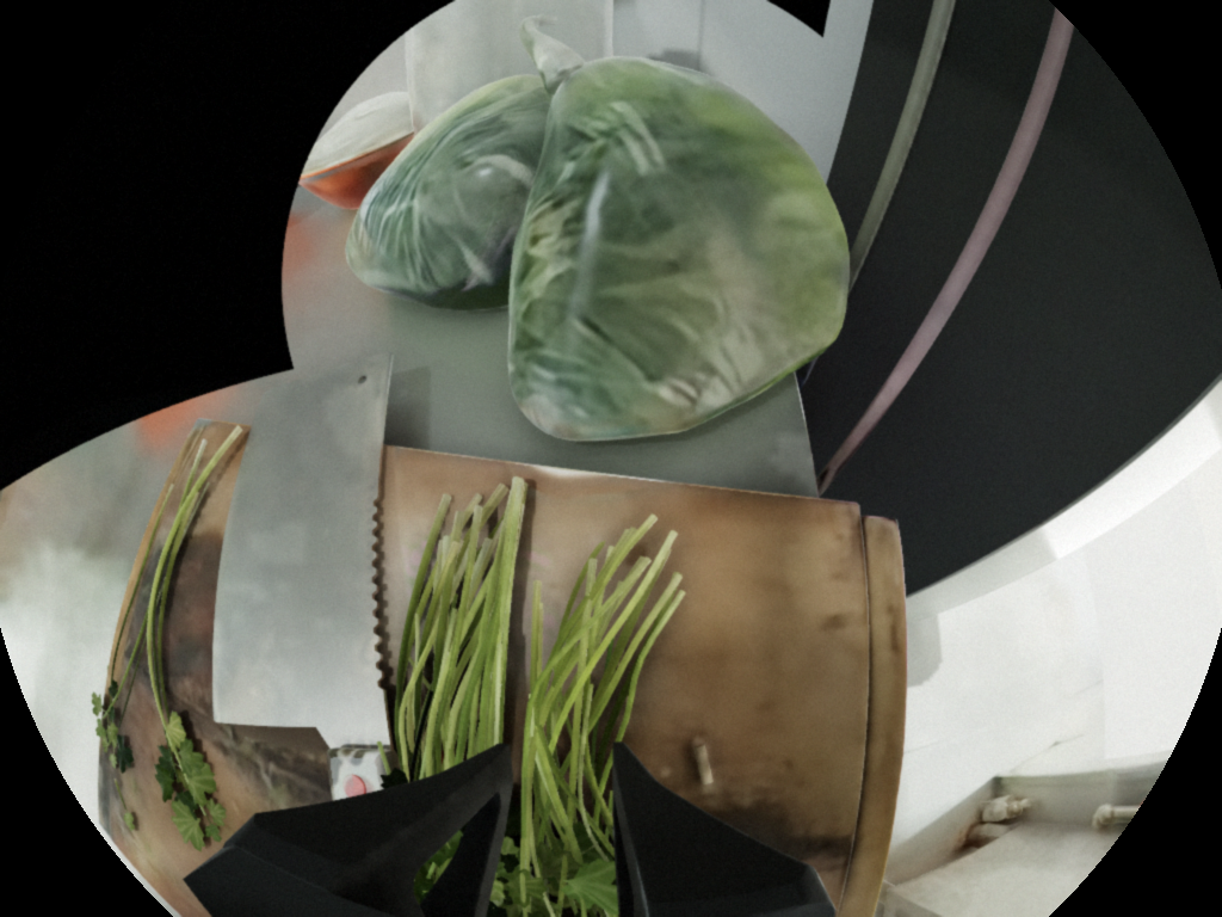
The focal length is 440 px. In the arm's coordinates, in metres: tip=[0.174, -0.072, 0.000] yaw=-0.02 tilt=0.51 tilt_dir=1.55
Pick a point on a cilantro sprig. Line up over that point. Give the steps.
Cilantro sprig: at (234, 434)
Going straight down, the gripper lands at: (570, 750)
Error right in the picture ≈ -0.203 m
Error up in the picture ≈ 0.127 m
Picture right, in the arm's axes = (cos(yaw), sin(yaw)) = (cos(-0.02), sin(-0.02)) = (1.000, -0.020)
Picture up, in the arm's axes = (-sin(yaw), cos(yaw)) = (0.020, 1.000)
Move = error right · picture right + error up · picture up = -0.203 · (1.000, -0.020) + 0.127 · (0.020, 1.000) = (-0.200, 0.131) m
Goal = tip + move = (0.174, -0.072) + (-0.200, 0.131) = (-0.026, 0.059) m
Length of the move = √((-0.200)² + 0.131²) = 0.239 m
Lined up before the move (within 0.02 m)? 0.239 ≥ 0.02, so no
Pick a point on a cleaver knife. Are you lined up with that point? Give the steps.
Cleaver knife: at (316, 633)
Going straight down, the gripper lands at: (570, 750)
Error right in the picture ≈ -0.106 m
Error up in the picture ≈ 0.031 m
Picture right, in the arm's axes = (cos(yaw), sin(yaw)) = (cos(-0.02), sin(-0.02)) = (1.000, -0.020)
Picture up, in the arm's axes = (-sin(yaw), cos(yaw)) = (0.020, 1.000)
Move = error right · picture right + error up · picture up = -0.106 · (1.000, -0.020) + 0.031 · (0.020, 1.000) = (-0.105, 0.033) m
Goal = tip + move = (0.174, -0.072) + (-0.105, 0.033) = (0.069, -0.039) m
Length of the move = √((-0.105)² + 0.033²) = 0.110 m
Lined up (within 0.02 m)? 0.110 ≥ 0.02, so no
